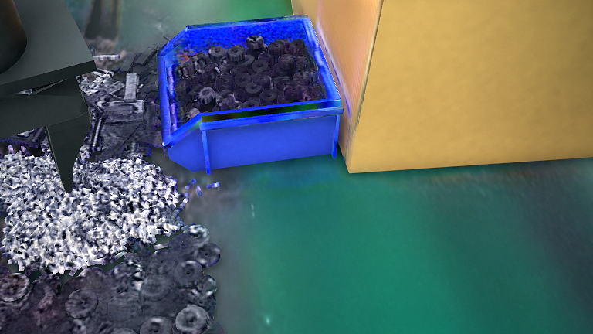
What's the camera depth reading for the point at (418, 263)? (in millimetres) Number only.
412

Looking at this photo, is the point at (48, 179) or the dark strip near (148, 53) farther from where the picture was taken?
dark strip near (148, 53)

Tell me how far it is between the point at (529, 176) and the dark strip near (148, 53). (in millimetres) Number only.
359

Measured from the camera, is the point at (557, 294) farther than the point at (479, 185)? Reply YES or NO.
NO

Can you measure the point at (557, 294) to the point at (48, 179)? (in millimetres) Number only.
380

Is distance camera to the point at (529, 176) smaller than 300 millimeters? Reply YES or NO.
NO

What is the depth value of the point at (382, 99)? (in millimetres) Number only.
414

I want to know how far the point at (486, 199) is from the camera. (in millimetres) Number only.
454

